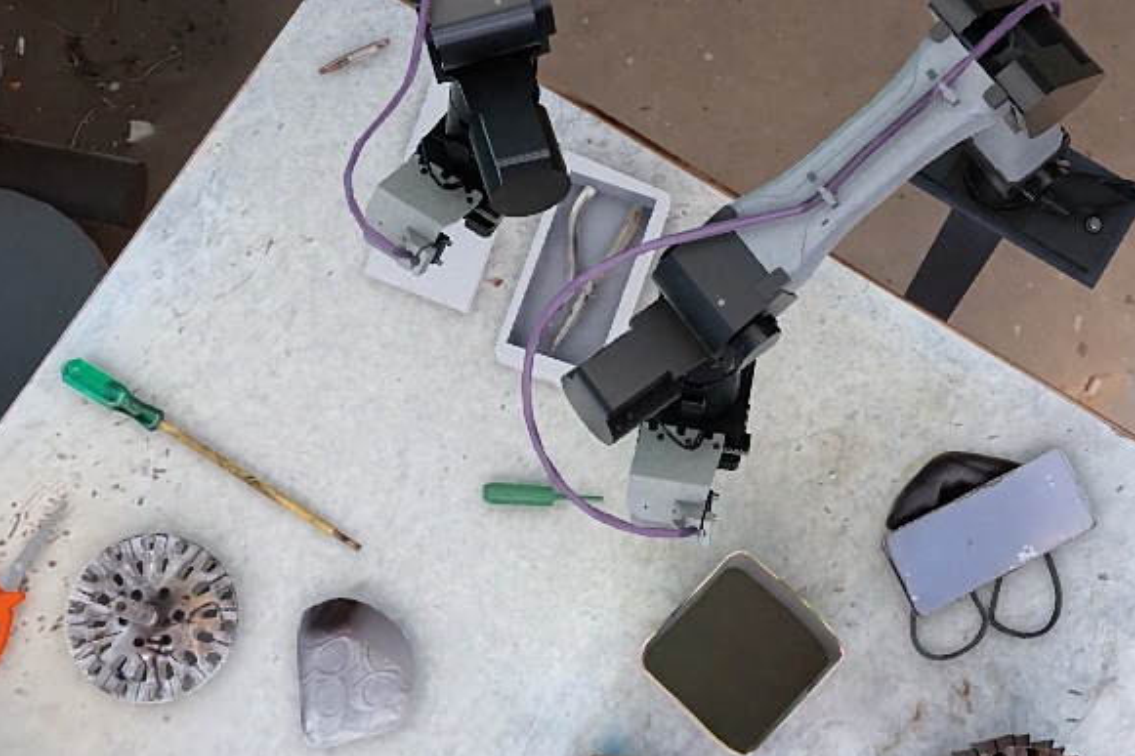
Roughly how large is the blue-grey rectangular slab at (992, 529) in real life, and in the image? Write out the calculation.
Physical size ≈ 17.0 cm
Opposite edges: (897, 579), (1080, 485)
Size in pixels = √((1080 - 897)² + (579 - 485)²) = 206 px
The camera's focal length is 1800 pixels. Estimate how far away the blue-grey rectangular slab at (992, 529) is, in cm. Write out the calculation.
Distance from the camera = focal length × physical size / size in pixels = 1800 × 17.0 / 206 = 148.5 cm
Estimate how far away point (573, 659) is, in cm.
144.3
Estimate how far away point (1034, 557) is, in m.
1.453
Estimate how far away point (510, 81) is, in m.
1.204
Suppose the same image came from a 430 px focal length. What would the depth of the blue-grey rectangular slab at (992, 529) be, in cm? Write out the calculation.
Distance from the camera = focal length × physical size / size in pixels = 430 × 17.0 / 206 = 35.5 cm
